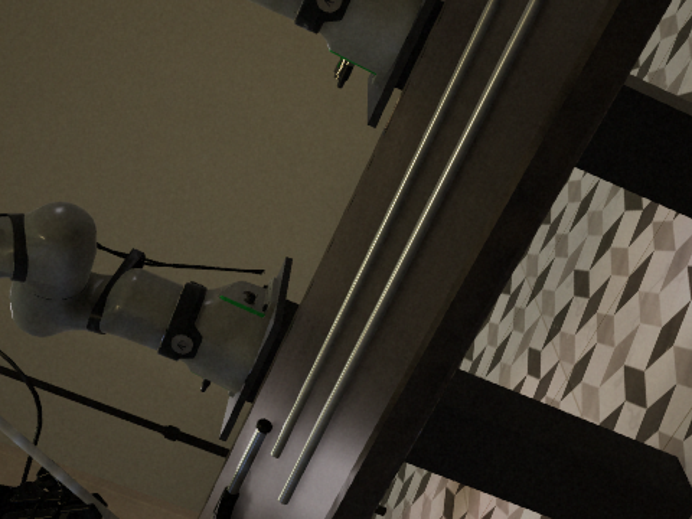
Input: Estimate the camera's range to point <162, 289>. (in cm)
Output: 146 centimeters
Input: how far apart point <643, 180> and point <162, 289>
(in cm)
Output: 72 centimeters
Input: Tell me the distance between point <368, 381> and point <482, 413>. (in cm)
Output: 87 centimeters
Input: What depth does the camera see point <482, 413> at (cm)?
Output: 155 centimeters
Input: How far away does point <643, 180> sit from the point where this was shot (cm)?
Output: 136 centimeters
